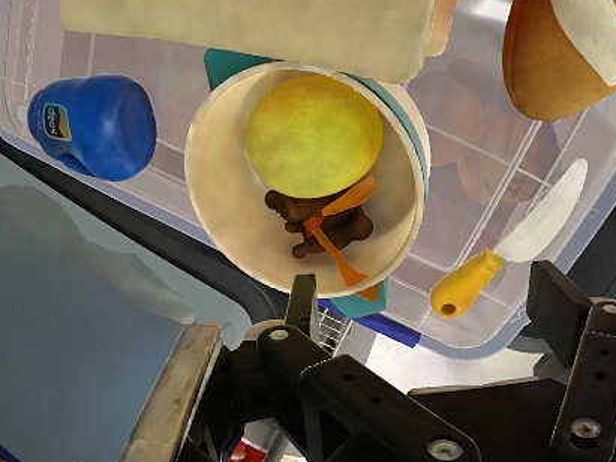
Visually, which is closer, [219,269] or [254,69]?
[254,69]

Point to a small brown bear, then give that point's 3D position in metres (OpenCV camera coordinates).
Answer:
[328, 230], at (0.012, 0.000, 0.269)

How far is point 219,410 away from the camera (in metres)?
0.111

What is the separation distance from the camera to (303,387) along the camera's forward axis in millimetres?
97

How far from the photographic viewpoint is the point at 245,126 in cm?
28.2

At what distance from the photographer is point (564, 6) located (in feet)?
0.507

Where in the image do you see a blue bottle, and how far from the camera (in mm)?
(87, 117), 265 mm

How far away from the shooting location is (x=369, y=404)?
82 millimetres

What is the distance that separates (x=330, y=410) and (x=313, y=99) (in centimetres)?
15.4

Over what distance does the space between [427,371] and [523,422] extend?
65.11 inches

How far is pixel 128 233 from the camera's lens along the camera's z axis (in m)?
0.429

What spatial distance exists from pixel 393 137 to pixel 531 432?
0.658ft

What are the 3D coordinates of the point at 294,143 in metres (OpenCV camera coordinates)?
(-0.006, -0.039, 0.210)

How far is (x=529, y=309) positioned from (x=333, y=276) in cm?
12.5

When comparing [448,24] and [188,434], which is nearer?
[188,434]

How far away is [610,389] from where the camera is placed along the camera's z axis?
75 mm

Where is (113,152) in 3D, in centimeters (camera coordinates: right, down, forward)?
(-11.9, -4.8, 27.3)

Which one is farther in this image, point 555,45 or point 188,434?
point 555,45

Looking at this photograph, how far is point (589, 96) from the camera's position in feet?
0.576

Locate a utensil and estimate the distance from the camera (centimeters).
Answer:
(543,225), 24.7 centimeters

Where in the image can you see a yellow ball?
(300, 156)
